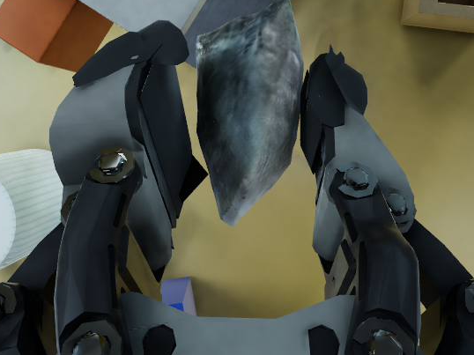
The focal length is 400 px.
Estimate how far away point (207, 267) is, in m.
0.368
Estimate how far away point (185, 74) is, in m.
0.370
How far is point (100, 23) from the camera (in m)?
0.199
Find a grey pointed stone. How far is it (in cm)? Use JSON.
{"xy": [245, 154], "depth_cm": 10.5}
